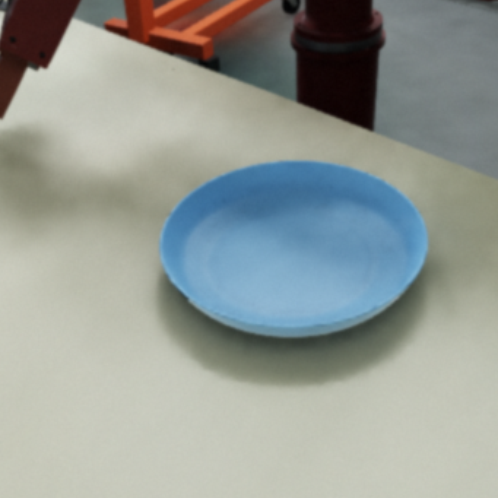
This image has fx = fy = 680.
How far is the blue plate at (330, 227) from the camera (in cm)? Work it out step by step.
True span: about 19.3 cm
Edges: (159, 249), (427, 249)
Span in the image = 427 - 159 = 268 px
Distance from the camera = focal length * true span / span in the image = 680 * 19.3 / 268 = 49.0 cm
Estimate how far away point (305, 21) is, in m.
1.021
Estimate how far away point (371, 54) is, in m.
1.023
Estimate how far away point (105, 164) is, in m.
0.632
